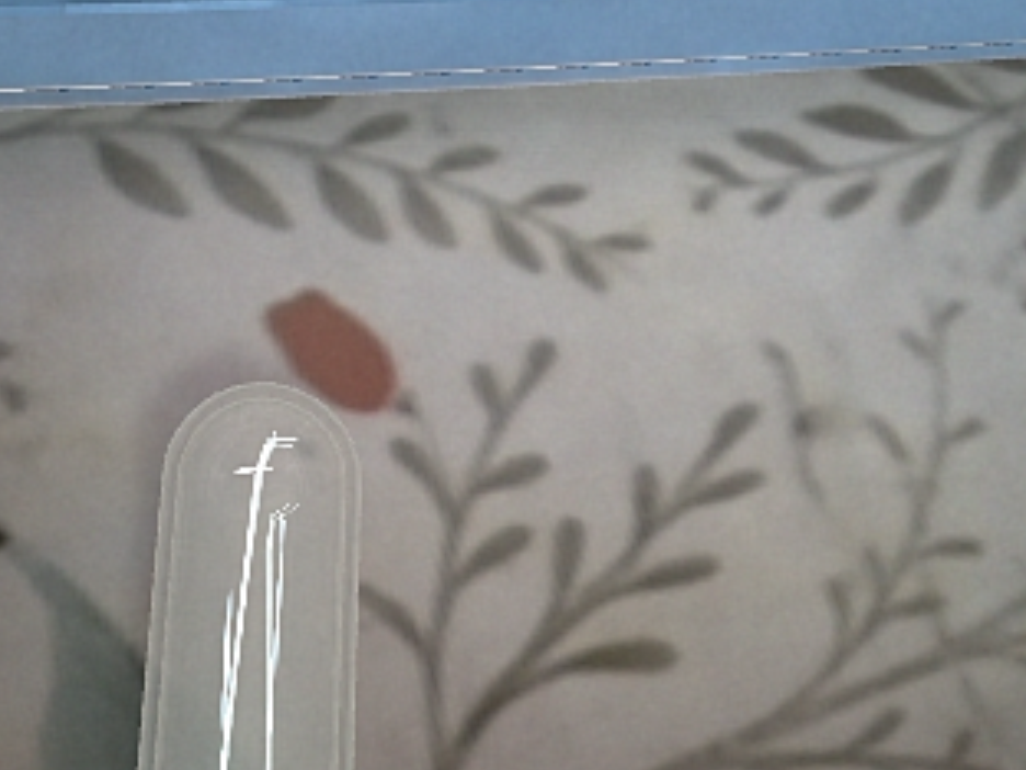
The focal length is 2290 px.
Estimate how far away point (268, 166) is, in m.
0.155
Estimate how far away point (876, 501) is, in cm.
15.5
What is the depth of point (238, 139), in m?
0.155
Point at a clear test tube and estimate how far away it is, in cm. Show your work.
Pixel: (225, 600)
Edges: (144, 684), (354, 690)
Size in pixels = √((354 − 144)² + (690 − 684)²) = 210 px
Real size ≈ 1.2 cm
Depth = focal length × real size ÷ size in pixels = 2290 × 1.2 ÷ 210 = 13.1 cm
